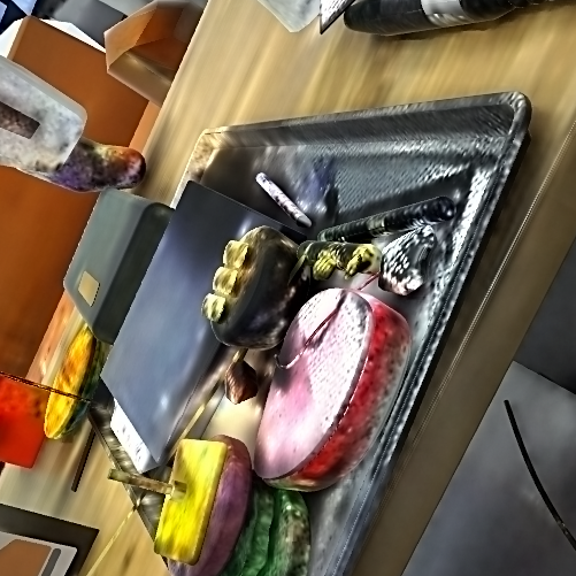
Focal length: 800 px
Along the camera's viewing axis, the spot at pixel column 567, row 369 is 111.6 centimeters out.
The depth of the spot at pixel column 320, row 252 is 49.0 centimeters.
In this image, the depth of the spot at pixel column 369, row 435 is roughly 39.6 centimeters.
In camera coordinates, the spot at pixel column 187, row 246 has a depth of 68.5 centimeters.
The spot at pixel column 227, row 359 is farther from the camera than the spot at pixel column 431, row 253 by 16.5 centimeters.
The distance between the lens and the spot at pixel column 322, row 327 is 42.6 centimeters.
